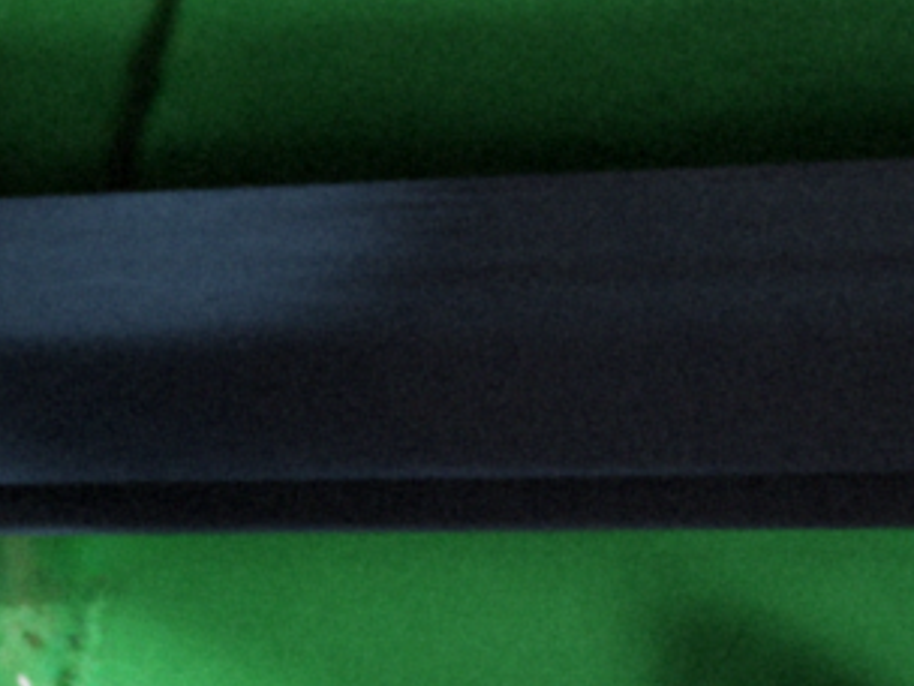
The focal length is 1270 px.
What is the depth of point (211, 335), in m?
0.188
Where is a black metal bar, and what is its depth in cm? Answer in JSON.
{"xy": [876, 329], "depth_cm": 17.6}
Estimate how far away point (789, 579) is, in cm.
20.5
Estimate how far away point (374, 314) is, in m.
0.185
